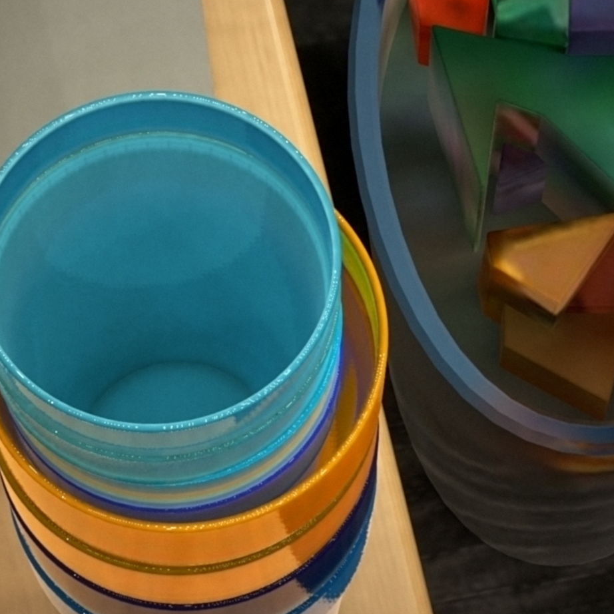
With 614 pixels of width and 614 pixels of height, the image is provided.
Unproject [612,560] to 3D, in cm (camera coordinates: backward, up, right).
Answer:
(-186.3, -17.2, 20.8)

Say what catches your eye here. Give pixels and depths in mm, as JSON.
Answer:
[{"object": "light blue cup", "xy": [204, 251], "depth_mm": 609}]

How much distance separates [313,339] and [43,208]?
74 mm

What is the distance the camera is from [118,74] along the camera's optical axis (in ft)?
2.822

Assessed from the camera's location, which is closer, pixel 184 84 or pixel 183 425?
pixel 183 425

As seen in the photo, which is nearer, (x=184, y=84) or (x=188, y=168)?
(x=188, y=168)

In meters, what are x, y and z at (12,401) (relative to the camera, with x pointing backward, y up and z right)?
(-0.555, -0.019, -0.060)

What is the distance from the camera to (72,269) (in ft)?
1.972

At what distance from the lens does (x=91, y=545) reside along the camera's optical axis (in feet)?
1.910

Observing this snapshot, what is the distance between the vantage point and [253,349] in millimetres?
640

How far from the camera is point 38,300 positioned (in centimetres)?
59.5

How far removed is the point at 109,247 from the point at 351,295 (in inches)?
2.14

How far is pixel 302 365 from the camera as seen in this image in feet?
1.757

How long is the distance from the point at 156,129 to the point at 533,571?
132.6 centimetres

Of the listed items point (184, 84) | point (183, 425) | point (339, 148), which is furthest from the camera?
point (339, 148)

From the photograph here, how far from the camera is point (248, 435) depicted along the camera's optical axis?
0.541m

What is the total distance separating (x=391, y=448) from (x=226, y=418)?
29.3 centimetres

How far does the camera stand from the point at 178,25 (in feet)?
2.844
